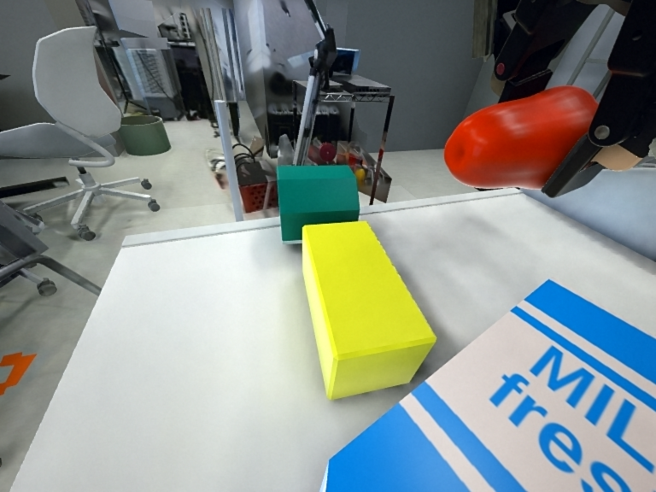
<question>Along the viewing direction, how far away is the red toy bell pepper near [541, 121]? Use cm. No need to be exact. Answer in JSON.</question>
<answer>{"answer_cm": 11}</answer>
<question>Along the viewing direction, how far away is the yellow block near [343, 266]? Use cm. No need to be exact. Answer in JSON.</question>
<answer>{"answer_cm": 8}</answer>
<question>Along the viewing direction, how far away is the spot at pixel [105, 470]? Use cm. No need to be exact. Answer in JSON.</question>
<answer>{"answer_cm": 6}</answer>
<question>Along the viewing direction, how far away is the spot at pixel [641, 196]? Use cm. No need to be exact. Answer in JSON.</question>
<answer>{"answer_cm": 15}</answer>
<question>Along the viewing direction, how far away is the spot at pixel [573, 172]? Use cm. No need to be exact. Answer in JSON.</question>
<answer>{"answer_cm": 11}</answer>
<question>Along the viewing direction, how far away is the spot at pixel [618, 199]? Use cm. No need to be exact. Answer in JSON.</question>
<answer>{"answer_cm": 16}</answer>
